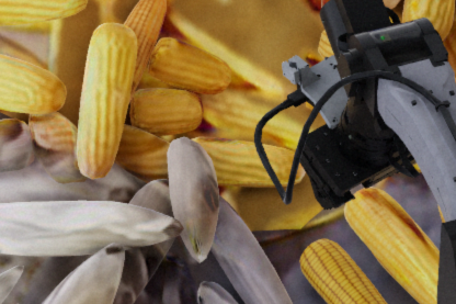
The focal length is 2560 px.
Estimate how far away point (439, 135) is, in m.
2.113
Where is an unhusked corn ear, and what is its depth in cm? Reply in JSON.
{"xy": [24, 225], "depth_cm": 252.8}
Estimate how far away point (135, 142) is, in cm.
264.7
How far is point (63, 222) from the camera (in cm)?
252.0
